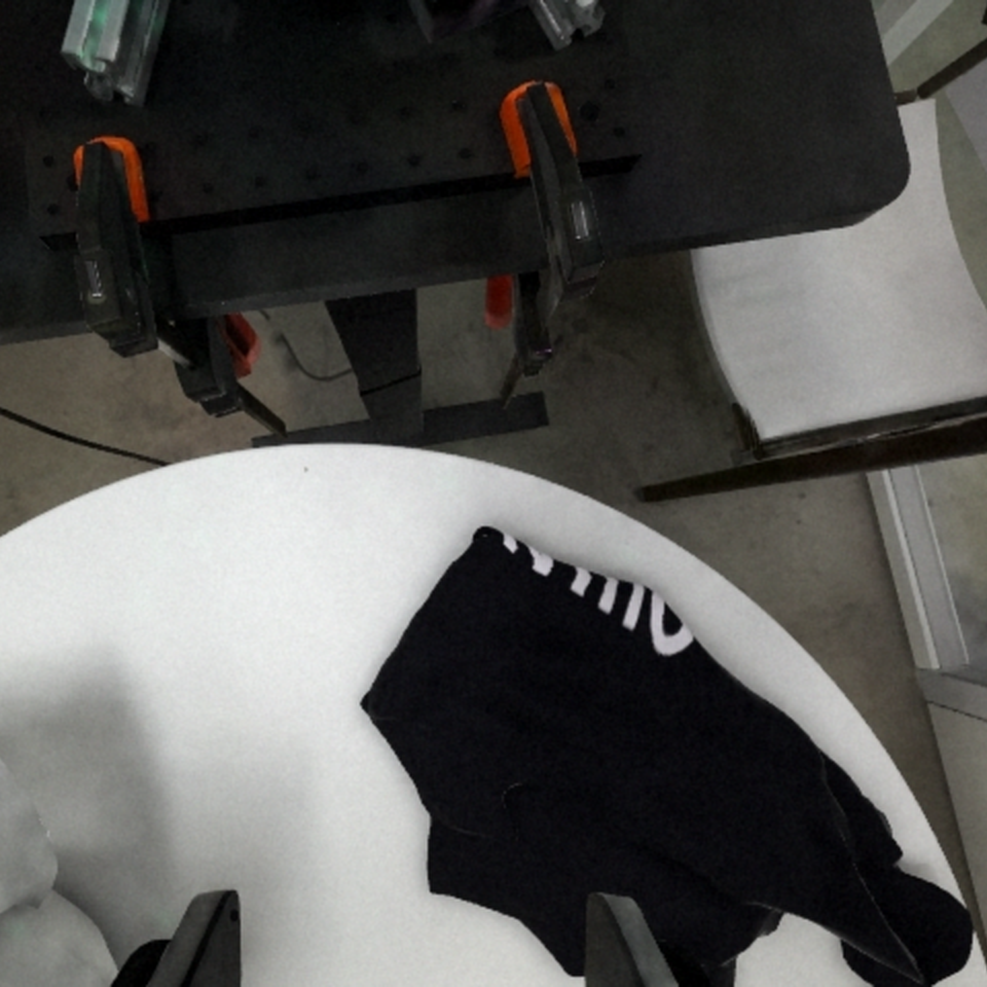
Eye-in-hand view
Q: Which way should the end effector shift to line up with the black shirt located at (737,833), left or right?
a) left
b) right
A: b
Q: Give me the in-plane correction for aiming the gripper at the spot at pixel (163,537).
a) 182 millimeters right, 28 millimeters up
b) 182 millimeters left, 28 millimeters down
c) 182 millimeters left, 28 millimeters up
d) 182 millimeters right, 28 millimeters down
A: c
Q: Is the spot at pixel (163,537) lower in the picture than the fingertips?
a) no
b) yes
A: a
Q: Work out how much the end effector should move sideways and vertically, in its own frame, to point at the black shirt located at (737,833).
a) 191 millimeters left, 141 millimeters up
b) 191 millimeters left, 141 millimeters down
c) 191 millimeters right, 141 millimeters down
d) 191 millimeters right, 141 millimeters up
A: c
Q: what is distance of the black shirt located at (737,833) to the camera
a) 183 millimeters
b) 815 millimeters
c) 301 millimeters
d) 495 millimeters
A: c
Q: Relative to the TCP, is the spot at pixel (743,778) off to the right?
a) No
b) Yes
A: b
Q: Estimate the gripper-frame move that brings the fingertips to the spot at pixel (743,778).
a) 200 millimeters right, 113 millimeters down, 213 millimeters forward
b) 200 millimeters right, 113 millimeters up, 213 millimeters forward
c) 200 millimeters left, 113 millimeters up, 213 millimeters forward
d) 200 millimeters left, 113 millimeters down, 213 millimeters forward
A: a
